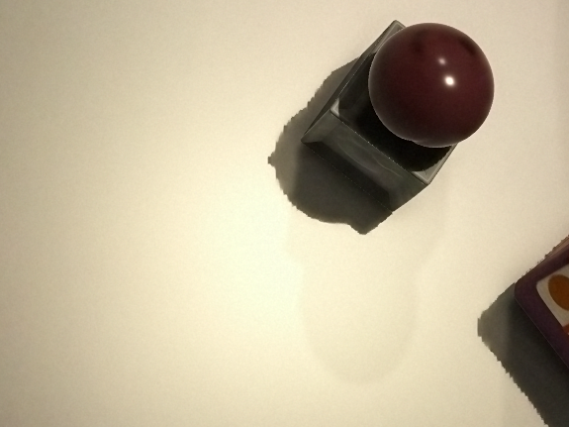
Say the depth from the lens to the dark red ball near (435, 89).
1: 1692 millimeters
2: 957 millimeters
2: 957 millimeters
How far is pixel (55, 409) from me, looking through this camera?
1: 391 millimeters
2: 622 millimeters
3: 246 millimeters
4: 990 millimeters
4: 990 millimeters
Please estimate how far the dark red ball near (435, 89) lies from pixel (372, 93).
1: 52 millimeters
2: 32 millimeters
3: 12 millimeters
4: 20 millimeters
2: 32 millimeters
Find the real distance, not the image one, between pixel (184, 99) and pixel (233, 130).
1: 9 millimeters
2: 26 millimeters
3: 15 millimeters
2: 26 millimeters
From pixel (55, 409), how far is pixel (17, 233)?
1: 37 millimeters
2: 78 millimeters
2: 78 millimeters
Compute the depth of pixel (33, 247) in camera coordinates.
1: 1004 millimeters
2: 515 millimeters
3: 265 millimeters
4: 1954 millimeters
1: 1004 millimeters
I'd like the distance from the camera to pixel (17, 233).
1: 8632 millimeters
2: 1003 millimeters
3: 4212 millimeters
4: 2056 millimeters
2: 1003 millimeters
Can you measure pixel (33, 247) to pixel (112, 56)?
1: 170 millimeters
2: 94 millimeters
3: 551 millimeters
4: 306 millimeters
2: 94 millimeters
